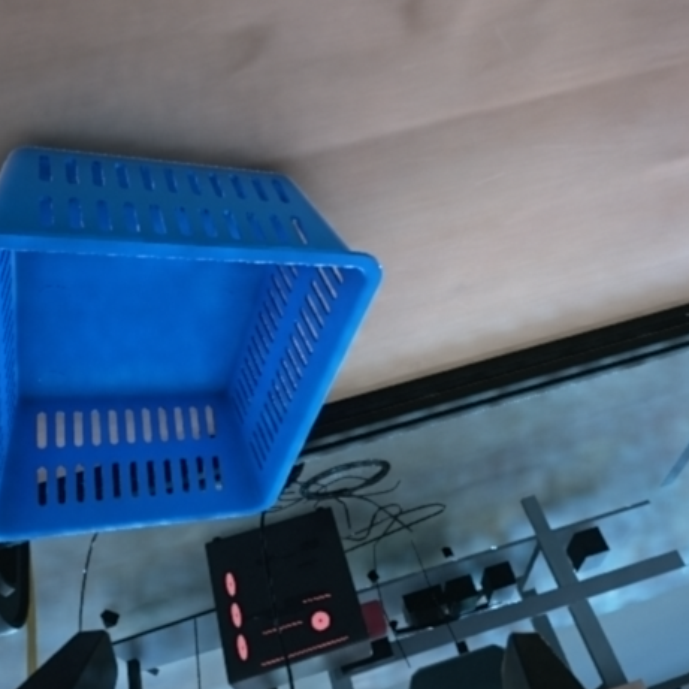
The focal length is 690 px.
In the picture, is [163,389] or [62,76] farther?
[163,389]

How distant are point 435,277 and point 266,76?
0.13 m

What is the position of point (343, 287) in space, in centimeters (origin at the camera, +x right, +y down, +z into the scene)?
(0.0, -1.8, 22.0)

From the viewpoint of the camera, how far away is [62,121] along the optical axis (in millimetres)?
206

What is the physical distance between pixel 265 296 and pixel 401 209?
63 millimetres

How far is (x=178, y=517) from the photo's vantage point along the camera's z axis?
28.9 cm

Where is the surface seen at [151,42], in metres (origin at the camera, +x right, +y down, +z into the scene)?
(-0.054, -0.085, 0.195)

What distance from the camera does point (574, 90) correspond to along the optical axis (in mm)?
249

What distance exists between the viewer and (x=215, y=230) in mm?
195

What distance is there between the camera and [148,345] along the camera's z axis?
0.942ft

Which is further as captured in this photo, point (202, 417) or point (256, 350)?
point (202, 417)

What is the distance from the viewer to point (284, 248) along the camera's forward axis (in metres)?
0.19

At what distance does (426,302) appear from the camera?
0.32 m

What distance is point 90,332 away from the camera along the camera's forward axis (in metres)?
0.27

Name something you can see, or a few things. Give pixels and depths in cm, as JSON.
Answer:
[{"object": "blue tray", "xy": [70, 271], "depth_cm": 24.7}]

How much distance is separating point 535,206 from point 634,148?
4.4 cm

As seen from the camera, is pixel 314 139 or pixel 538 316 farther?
pixel 538 316

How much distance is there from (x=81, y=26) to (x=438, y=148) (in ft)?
0.41
